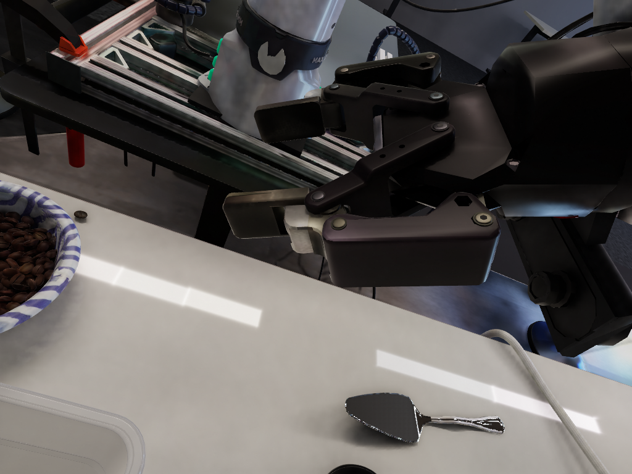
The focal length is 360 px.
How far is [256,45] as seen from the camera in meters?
0.432

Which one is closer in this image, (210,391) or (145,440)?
(145,440)

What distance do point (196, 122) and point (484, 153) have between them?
0.430m

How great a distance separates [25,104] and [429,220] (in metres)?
0.525

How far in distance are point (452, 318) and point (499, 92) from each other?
179.9 centimetres

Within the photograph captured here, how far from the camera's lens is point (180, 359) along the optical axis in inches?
12.68

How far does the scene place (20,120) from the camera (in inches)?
56.58

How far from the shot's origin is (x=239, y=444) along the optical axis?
301 mm

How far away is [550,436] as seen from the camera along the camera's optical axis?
0.447 meters

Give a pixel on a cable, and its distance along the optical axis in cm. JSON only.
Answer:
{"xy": [557, 406], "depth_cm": 46.2}

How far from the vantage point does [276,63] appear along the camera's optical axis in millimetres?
439

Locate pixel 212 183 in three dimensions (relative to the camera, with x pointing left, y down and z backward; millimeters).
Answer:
(139, -72, -487)

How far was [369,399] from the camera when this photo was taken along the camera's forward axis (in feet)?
1.158

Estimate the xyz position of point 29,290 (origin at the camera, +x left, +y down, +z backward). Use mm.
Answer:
(230, 43, -290)

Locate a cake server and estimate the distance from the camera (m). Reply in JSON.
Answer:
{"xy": [368, 407], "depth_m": 0.347}

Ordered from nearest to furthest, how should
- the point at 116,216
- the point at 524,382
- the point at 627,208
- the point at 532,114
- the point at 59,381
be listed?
the point at 532,114 < the point at 627,208 < the point at 59,381 < the point at 116,216 < the point at 524,382

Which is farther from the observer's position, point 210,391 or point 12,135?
point 12,135

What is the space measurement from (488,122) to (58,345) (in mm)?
340

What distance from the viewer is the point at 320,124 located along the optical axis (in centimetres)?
20.4
